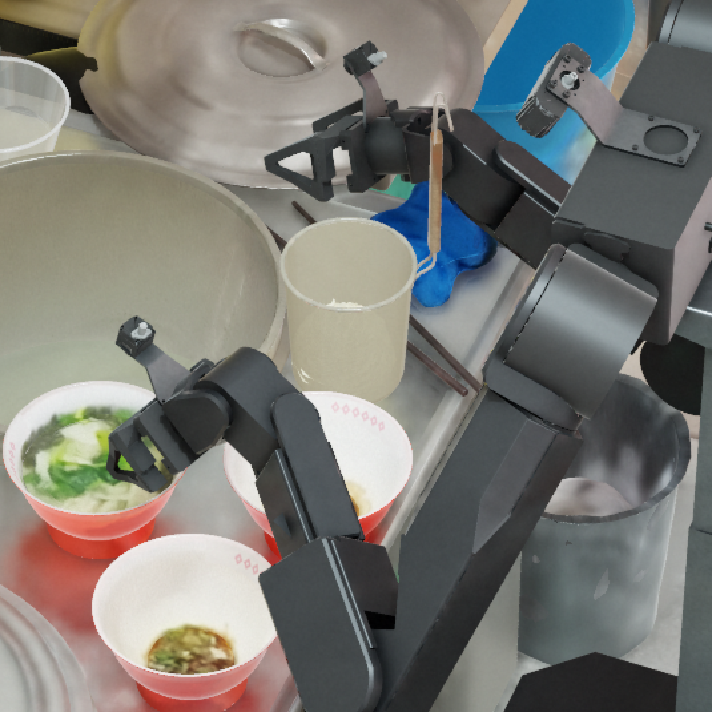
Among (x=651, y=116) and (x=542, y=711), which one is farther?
(x=542, y=711)

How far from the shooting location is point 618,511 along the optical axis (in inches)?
215.99

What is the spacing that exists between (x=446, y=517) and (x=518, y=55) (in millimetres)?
1999

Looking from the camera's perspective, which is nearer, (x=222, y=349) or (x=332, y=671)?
(x=332, y=671)

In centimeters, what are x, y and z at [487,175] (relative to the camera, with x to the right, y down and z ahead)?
(12.8, -17.5, 466.1)

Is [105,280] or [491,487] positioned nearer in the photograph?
[491,487]

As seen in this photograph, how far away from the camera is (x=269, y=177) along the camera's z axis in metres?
4.92

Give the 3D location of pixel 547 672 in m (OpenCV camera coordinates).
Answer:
(0.207, 0.342, 5.199)

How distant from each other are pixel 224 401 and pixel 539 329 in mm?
345

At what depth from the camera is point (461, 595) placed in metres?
4.17

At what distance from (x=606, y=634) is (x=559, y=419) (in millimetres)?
1375

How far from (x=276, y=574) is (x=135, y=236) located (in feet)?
2.76

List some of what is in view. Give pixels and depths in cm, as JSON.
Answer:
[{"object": "beige cylindrical container", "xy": [333, 337], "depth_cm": 463.3}]

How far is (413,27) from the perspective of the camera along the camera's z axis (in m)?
5.10

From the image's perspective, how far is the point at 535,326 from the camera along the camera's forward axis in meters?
4.11

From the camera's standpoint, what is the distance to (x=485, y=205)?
184.16 inches

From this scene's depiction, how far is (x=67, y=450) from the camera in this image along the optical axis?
15.039 ft

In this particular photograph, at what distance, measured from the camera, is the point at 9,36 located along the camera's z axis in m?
5.17
